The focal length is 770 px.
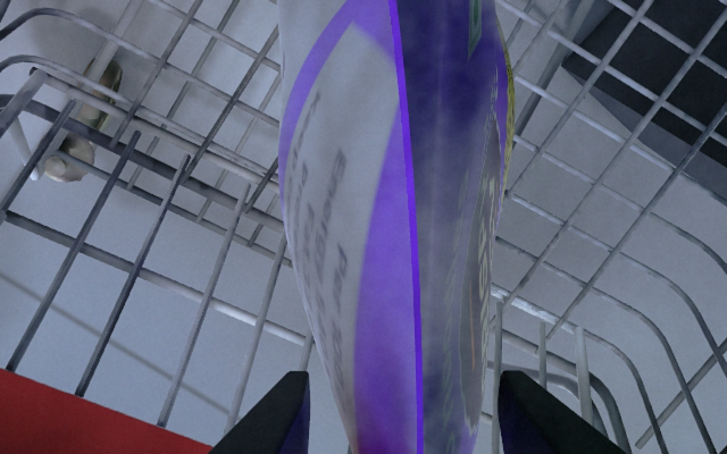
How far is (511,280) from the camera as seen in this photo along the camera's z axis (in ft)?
3.080

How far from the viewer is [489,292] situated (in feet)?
0.624

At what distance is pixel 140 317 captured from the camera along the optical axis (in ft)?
3.004

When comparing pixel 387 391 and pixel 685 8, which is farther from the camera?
pixel 685 8

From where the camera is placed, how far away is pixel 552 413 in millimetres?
130

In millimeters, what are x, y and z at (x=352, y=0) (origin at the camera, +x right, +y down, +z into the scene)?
(-3, -62, 209)

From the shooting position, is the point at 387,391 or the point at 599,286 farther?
the point at 599,286

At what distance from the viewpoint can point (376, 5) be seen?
0.564 feet

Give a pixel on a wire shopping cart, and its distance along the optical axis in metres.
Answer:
(41, 408), 0.258 metres

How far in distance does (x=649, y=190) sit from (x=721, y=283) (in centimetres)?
17.1

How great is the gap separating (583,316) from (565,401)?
12.9 centimetres

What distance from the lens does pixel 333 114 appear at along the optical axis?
169 mm

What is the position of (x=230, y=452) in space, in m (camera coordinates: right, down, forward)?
(-0.020, 0.034, 0.117)

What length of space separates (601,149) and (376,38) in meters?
0.778

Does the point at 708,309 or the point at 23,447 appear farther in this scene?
the point at 708,309

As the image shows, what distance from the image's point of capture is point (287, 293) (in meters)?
0.920

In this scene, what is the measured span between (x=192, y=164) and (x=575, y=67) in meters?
0.546

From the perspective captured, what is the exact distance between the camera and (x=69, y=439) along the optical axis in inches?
10.09
